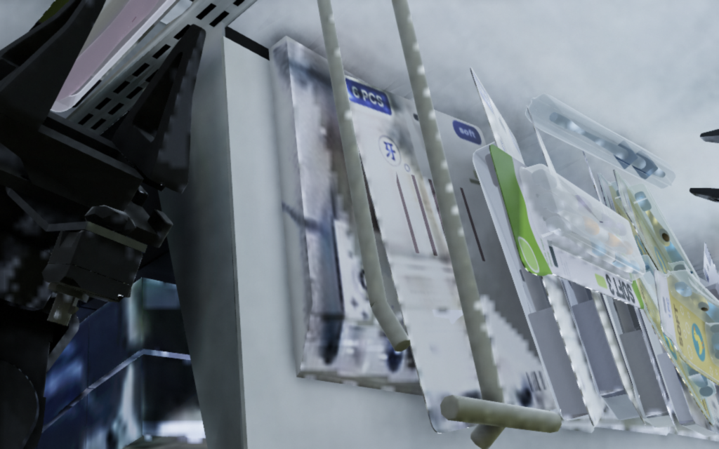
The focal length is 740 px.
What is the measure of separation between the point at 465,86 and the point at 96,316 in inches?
12.74

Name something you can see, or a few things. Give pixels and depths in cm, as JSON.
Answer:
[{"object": "wire hook", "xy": [486, 367], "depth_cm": 16.1}, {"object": "slim translucent case", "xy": [592, 140], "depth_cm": 61.7}]

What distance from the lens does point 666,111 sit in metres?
0.65

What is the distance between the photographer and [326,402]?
0.41 meters

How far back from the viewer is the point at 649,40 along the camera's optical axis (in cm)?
55.5

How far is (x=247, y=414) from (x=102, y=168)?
0.456ft

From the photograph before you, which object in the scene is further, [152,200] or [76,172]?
[152,200]

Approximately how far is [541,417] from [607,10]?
42.8 cm

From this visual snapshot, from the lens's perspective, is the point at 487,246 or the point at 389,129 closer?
the point at 389,129

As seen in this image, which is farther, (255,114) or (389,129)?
(389,129)

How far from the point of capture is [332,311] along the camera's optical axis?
417 mm

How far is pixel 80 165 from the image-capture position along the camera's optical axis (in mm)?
322

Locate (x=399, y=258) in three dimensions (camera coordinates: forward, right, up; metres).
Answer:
(0.451, 0.024, -0.021)

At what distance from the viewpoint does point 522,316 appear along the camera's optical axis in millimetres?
544

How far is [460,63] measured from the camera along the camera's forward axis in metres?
0.55

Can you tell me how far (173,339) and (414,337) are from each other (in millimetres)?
160

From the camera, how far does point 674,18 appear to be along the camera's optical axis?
1.759ft

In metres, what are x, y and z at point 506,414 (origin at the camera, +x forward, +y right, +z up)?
(0.153, 0.031, -0.039)
